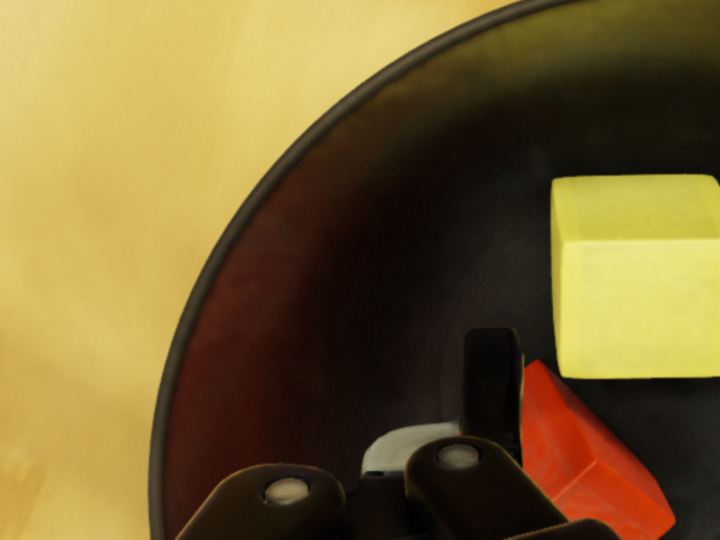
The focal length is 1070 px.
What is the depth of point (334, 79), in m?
0.223
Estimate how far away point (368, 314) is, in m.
0.225
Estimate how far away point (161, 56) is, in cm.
22.2
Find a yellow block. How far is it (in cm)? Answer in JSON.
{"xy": [640, 280], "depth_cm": 19.8}
